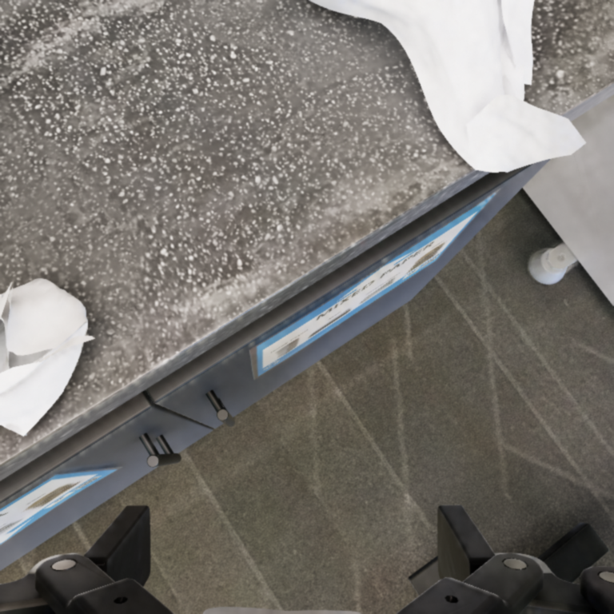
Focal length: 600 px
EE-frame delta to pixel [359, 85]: 3.6 cm to the right, 19.9 cm up, 19.1 cm forward
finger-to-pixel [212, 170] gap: 22.7 cm
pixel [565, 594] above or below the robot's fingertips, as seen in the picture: below
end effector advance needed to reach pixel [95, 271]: 14.8 cm
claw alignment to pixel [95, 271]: 11.4 cm to the left, 8.3 cm up
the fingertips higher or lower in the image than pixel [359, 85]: lower
